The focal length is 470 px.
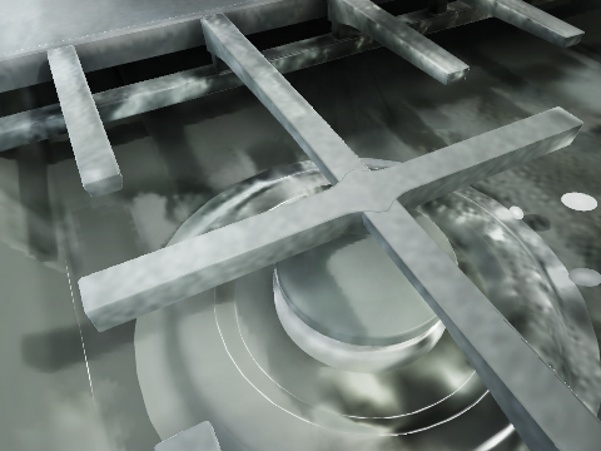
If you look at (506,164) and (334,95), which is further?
(334,95)

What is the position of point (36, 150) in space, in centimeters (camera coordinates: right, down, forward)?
(-12.1, -3.4, 21.6)

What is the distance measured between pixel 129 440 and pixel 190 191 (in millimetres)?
102

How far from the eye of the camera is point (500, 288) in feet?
0.515

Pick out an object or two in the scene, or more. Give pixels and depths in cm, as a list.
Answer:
- cast iron grate (224, 261): 11.0 cm

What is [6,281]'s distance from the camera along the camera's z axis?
0.147m

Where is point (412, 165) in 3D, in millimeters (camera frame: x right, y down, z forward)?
(31, -17, 131)

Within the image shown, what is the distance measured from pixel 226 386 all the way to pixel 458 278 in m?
0.071

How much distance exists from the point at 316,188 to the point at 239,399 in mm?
89

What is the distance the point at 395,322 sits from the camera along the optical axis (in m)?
0.130

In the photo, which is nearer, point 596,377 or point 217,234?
point 217,234

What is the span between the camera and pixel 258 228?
0.116m

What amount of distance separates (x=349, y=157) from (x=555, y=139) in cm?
6.4

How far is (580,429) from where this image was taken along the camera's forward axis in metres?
0.083

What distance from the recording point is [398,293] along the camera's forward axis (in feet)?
0.446

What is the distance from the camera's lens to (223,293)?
0.514 feet

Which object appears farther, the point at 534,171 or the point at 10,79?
the point at 534,171

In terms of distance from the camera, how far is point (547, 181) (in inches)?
7.94
